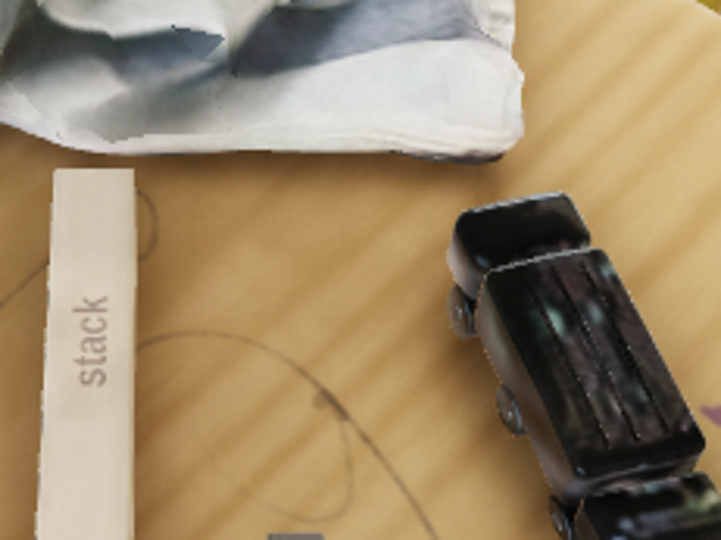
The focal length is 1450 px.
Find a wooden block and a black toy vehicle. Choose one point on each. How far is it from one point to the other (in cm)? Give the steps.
Wooden block: at (95, 532), depth ≈ 21.7 cm
Black toy vehicle: at (632, 404), depth ≈ 23.5 cm
Offset in the image plane ≈ 8.8 cm
Depth offset = 23.5 - 21.7 = 1.8 cm
Total distance = sqrt(offset in the image plane^2 + depth offset^2) = sqrt(8.8^2 + 1.8^2) = 9.0 cm
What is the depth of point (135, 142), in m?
0.284
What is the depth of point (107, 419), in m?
0.227
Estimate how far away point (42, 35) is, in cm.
28.1
